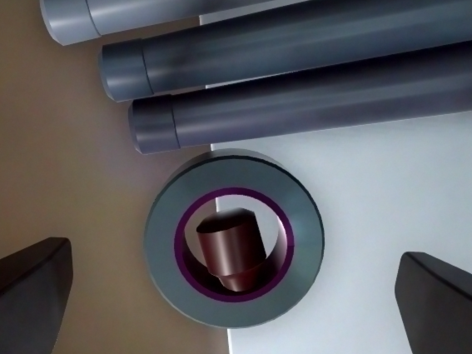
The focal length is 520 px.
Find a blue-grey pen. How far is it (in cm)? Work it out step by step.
Position in the image: (166, 60)
Endpoints: (283, 5), (296, 70)
Apparent size = √((296 − 283)² + (70 − 5)²) = 66 px
True size ≈ 1.5 cm
Depth = focal length × true size ÷ apparent size = 520 × 1.5 ÷ 66 = 11.8 cm
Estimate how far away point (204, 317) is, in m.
0.130
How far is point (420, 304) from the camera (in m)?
0.097
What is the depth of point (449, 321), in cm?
8.8
